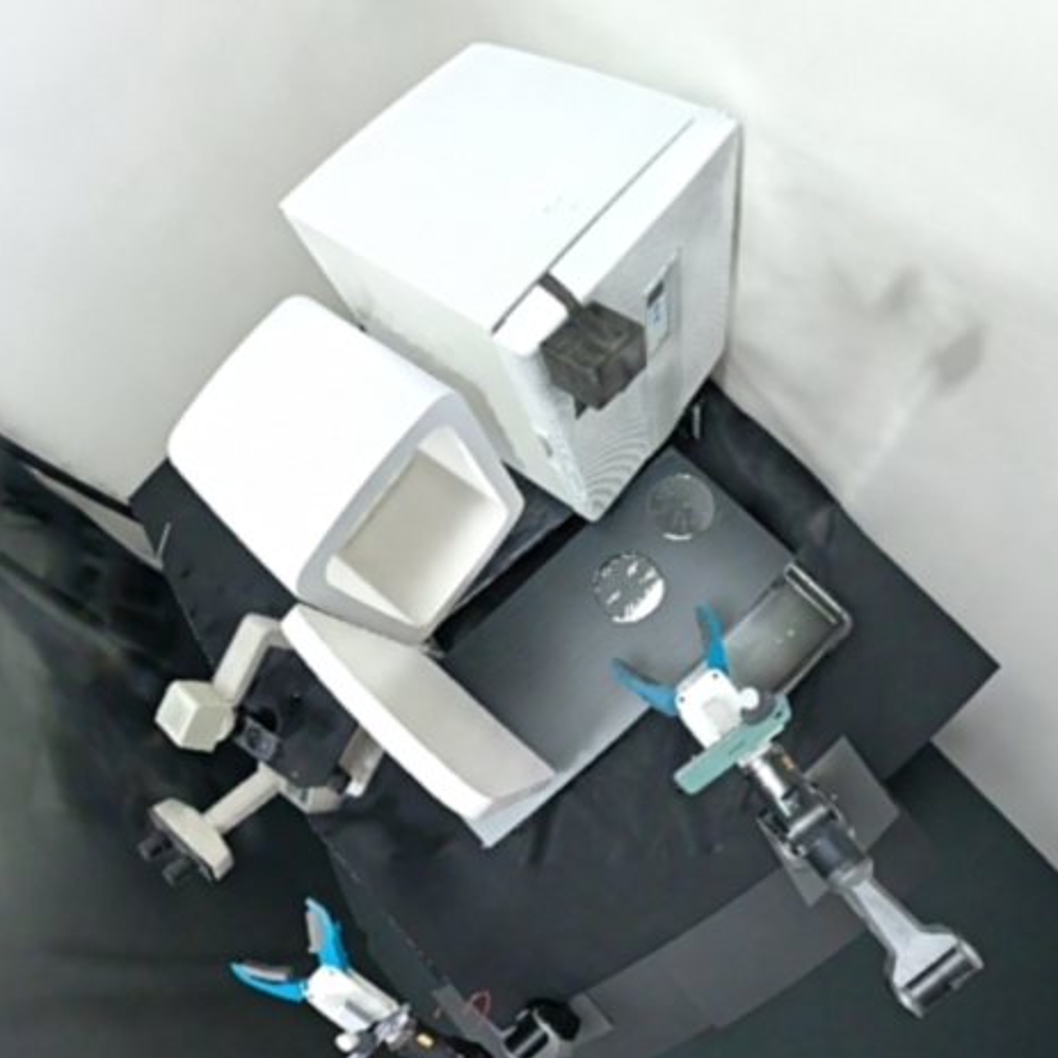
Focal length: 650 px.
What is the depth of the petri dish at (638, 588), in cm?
90.1
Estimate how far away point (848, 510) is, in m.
1.04
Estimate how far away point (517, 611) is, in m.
0.90
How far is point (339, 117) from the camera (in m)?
1.08
